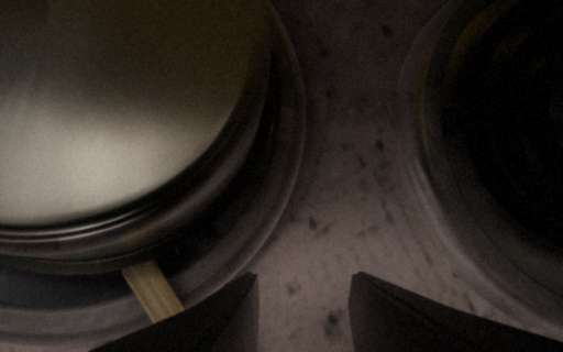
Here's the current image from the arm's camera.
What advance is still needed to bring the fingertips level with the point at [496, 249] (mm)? 26 millimeters
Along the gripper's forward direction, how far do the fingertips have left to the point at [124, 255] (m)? 0.008 meters
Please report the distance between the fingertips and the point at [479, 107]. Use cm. 8.0 centimeters
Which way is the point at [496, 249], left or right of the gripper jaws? Right
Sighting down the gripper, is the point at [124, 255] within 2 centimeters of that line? Nope
